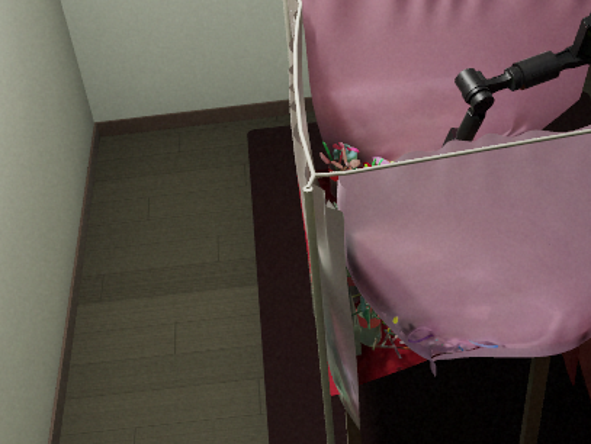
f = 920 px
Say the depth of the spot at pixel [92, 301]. roughly 345 cm
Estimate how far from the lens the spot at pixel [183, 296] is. roughly 343 cm
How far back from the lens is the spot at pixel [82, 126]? roughly 394 cm
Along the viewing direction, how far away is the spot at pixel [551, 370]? roughly 304 cm
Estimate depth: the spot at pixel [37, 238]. roughly 303 cm
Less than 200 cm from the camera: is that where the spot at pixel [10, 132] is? no
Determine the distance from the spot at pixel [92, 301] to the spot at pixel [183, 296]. roughly 35 cm
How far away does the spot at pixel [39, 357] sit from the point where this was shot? roughly 290 cm
